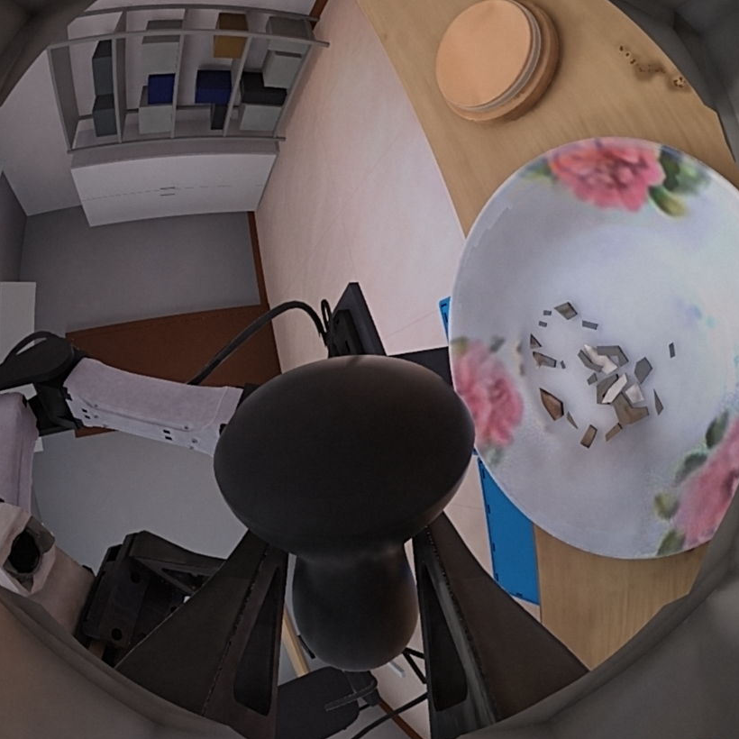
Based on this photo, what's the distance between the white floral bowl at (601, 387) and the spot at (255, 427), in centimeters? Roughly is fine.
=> 18
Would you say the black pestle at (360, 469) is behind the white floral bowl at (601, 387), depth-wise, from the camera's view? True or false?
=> False.
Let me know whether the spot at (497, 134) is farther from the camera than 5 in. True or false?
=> True.
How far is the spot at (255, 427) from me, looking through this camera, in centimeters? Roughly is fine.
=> 6
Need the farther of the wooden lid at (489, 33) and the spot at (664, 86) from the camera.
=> wooden lid at (489, 33)
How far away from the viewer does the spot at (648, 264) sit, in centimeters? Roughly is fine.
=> 14
